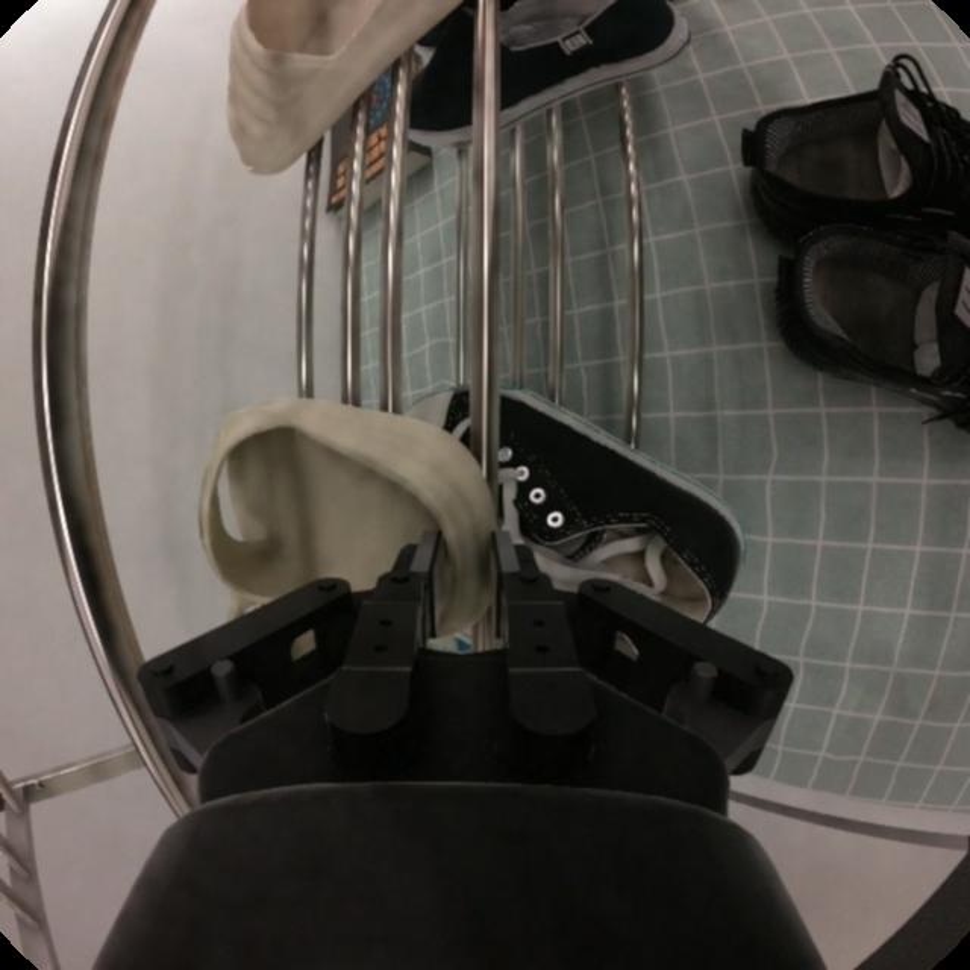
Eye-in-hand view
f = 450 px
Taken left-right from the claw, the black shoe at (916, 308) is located 27 cm to the right.
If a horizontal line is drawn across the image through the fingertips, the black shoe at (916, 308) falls above it.
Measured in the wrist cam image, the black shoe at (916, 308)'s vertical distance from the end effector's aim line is 13 cm up.
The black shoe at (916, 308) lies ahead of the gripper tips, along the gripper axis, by 4 cm.
